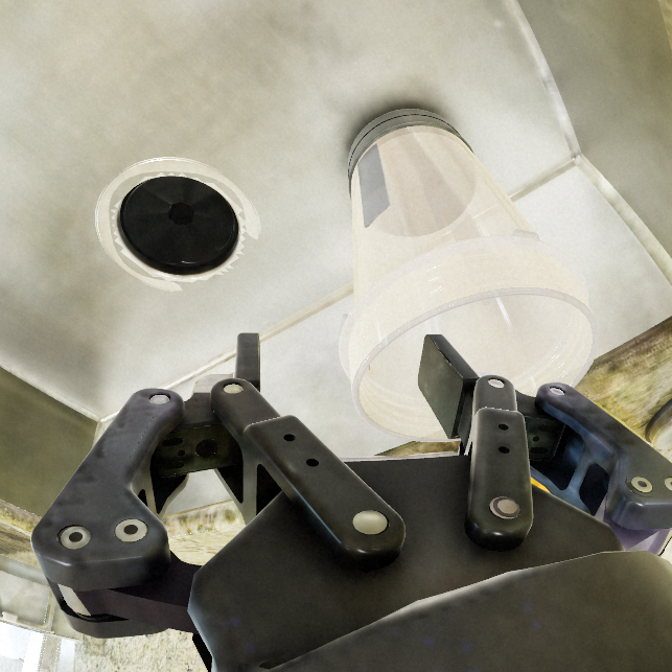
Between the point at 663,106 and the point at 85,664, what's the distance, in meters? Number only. 0.745
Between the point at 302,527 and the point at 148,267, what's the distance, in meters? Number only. 0.291
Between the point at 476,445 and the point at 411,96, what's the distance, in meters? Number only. 0.211
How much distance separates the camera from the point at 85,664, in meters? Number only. 0.446
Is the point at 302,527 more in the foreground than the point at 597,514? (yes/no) Yes.
